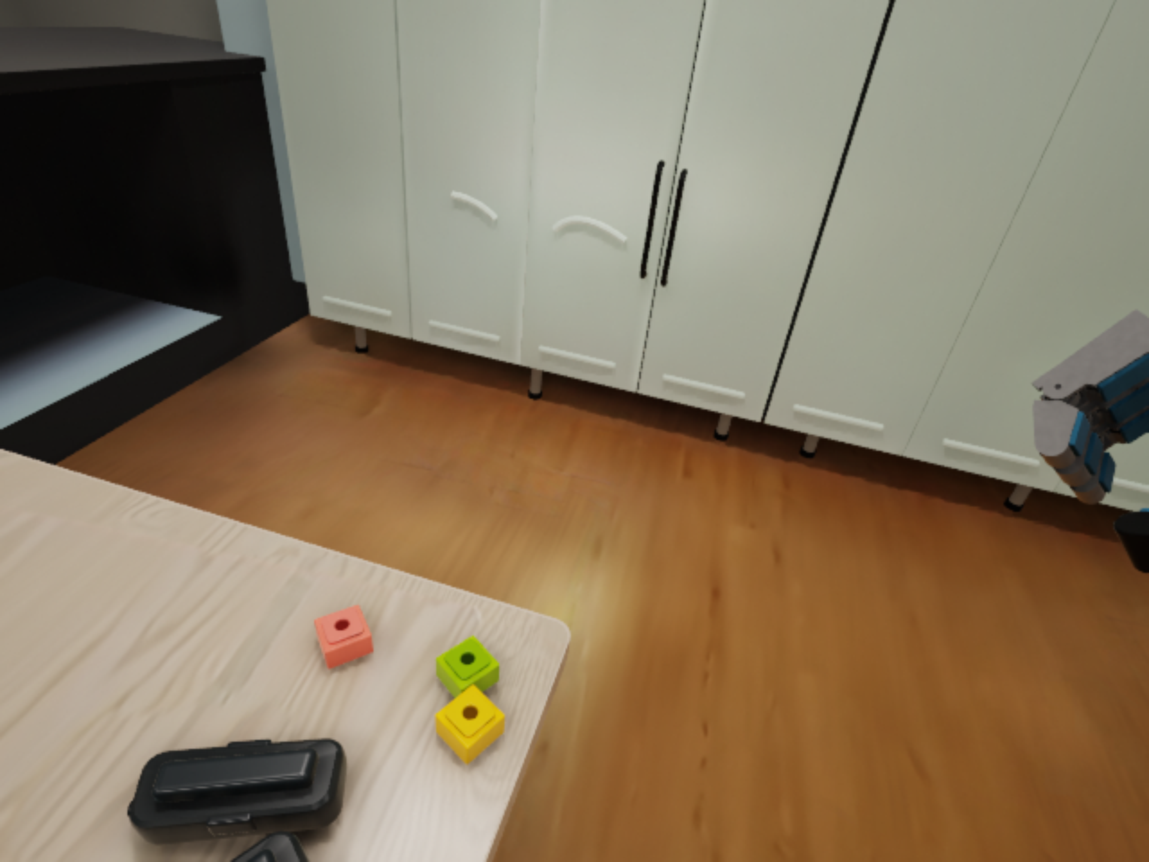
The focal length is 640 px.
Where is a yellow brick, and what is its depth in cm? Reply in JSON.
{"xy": [473, 724], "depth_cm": 40.2}
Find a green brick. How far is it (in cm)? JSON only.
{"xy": [469, 663], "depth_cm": 44.1}
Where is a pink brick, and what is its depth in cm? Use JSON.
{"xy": [343, 647], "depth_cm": 44.4}
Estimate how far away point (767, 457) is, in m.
2.05
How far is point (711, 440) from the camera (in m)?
2.09
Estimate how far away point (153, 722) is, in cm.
40.7
